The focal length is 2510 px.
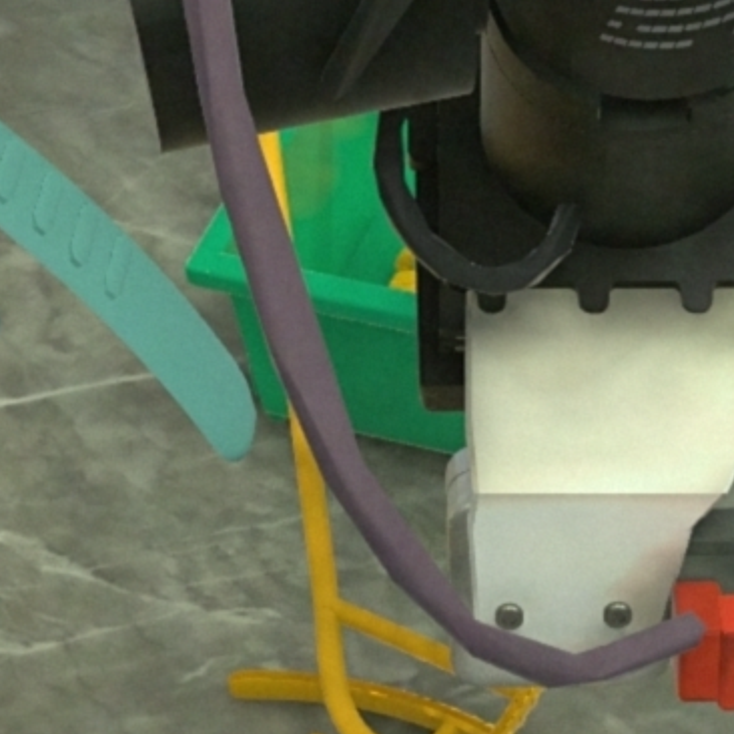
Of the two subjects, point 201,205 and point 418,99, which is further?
point 201,205

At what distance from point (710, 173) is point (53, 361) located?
1.418 ft

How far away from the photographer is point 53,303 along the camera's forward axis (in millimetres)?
886

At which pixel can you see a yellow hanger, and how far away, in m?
(325, 626), 0.639 m

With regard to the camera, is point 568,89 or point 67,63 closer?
point 568,89

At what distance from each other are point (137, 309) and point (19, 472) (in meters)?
0.552

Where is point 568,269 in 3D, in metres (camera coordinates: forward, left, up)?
(0.491, -0.039, 0.019)

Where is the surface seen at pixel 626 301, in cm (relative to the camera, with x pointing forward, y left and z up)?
(49.0, -5.1, 1.3)

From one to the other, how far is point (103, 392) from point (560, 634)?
0.405m

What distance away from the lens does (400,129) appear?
0.459m

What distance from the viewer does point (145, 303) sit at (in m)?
0.290

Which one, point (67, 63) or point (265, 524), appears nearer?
point (265, 524)

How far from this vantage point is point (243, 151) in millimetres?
366

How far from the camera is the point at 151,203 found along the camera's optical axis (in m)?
0.917

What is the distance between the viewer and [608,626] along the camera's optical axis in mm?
470

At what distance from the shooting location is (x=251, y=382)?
0.850m

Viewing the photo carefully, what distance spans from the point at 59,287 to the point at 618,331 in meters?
0.437

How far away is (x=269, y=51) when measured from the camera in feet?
1.324
